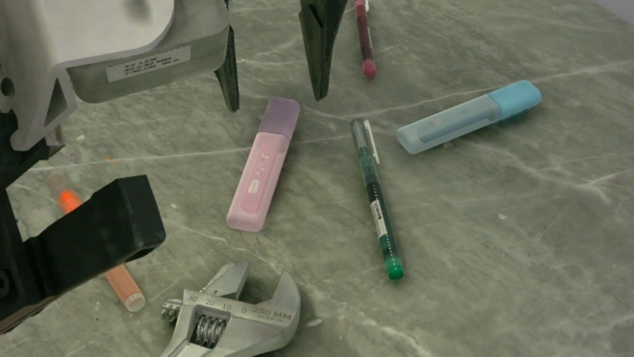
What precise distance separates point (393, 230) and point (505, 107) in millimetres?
144

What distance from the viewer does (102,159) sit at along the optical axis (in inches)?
20.71

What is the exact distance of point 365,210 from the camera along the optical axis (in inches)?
19.78

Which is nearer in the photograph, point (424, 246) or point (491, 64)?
point (424, 246)

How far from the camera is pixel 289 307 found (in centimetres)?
42.2

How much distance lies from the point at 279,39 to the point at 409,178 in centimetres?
19.3

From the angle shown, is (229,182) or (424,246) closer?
(424,246)

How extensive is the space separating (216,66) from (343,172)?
0.329 meters

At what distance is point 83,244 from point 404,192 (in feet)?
1.029

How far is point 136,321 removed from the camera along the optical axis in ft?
1.416

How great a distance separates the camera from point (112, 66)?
179mm

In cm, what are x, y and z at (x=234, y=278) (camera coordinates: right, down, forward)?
(-4.8, 5.8, 43.8)

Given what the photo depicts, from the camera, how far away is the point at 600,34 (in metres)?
0.671

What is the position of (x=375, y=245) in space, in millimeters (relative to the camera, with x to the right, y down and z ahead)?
(37, 43, 480)

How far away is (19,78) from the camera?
19.8cm

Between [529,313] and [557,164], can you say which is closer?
[529,313]

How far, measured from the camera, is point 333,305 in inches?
17.54
